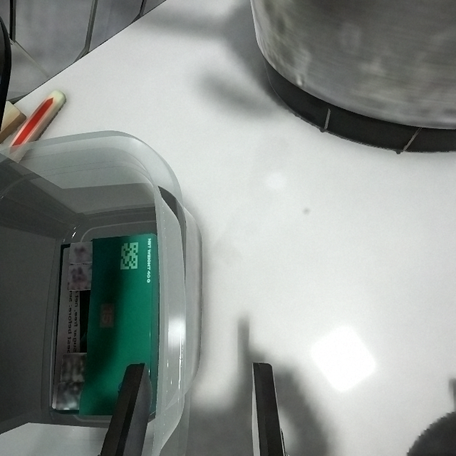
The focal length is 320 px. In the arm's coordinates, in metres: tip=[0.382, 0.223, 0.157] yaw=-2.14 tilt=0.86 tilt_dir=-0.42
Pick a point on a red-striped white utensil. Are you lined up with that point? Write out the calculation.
Red-striped white utensil: pixel (30, 133)
Going straight down, the gripper lands at: (242, 347)
Error right in the picture: about -0.184 m
Error up in the picture: about 0.177 m
Picture right, in the arm's axes = (cos(yaw), sin(yaw)) = (cos(-2.14), sin(-2.14)) = (-0.539, -0.842)
Picture up, in the arm's axes = (-sin(yaw), cos(yaw)) = (0.842, -0.539)
Move = error right * picture right + error up * picture up = -0.184 * (-0.539, -0.842) + 0.177 * (0.842, -0.539) = (0.248, 0.060) m
Goal = tip + move = (0.382, 0.223) + (0.248, 0.060) = (0.630, 0.283) m
Length of the move = sqrt(0.248^2 + 0.060^2) = 0.255 m
Lined up (within 0.02 m)? 0.255 >= 0.02, so no
